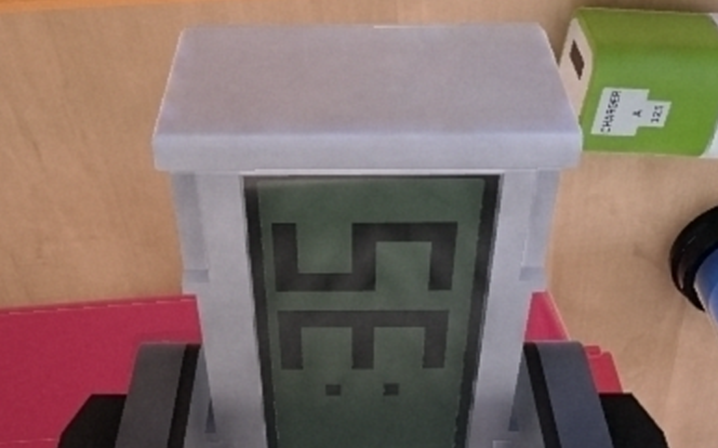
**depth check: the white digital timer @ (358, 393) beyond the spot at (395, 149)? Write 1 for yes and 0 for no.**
1

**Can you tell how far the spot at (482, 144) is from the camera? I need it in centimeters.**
It's roughly 7.0 centimeters from the lens.

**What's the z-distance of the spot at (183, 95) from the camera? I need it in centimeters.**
It's 7.3 centimeters away.

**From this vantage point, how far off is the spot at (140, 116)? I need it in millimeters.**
I'd say 263 millimeters.

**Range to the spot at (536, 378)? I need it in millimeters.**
It's 96 millimeters away.

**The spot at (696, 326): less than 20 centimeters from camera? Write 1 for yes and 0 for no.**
0

